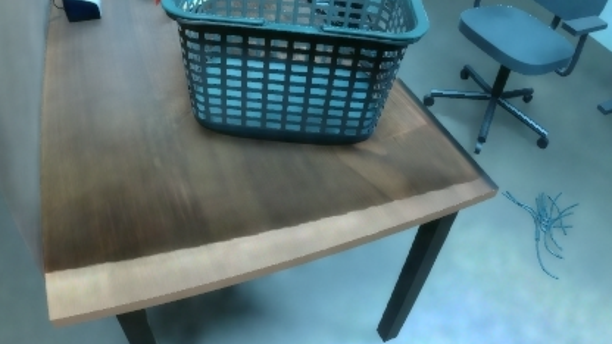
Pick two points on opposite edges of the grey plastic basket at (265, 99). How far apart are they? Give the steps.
True span ≈ 36.8 cm
Opposite edges: (179, 37), (402, 59)
Span in the image = √((402 − 179)² + (59 − 37)²) = 224 px
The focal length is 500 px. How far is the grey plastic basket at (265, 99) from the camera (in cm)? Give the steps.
Distance from the camera = focal length × true span ÷ span in the image = 500 × 36.8 ÷ 224 = 82.1 cm
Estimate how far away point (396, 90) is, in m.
1.139
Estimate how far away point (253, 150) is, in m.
0.909
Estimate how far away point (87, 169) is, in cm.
79.2
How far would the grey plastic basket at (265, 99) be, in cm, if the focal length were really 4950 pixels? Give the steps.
Distance from the camera = focal length × true span ÷ span in the image = 4950 × 36.8 ÷ 224 = 813.2 cm
